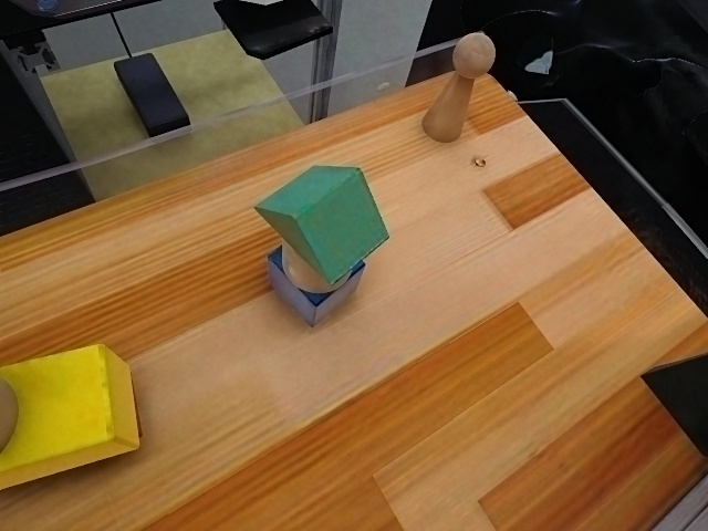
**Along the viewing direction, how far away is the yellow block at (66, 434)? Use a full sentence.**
The picture puts the yellow block at (66, 434) at a depth of 4.9 in.

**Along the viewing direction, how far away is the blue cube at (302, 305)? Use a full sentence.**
The picture puts the blue cube at (302, 305) at a depth of 7.7 in.

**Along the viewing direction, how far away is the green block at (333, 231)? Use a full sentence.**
The picture puts the green block at (333, 231) at a depth of 5.9 in.

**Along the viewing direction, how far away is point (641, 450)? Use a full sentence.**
The picture puts point (641, 450) at a depth of 8.1 in.

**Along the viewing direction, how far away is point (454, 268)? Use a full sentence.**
The picture puts point (454, 268) at a depth of 9.1 in.

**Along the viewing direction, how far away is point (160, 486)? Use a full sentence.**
The picture puts point (160, 486) at a depth of 6.8 in.

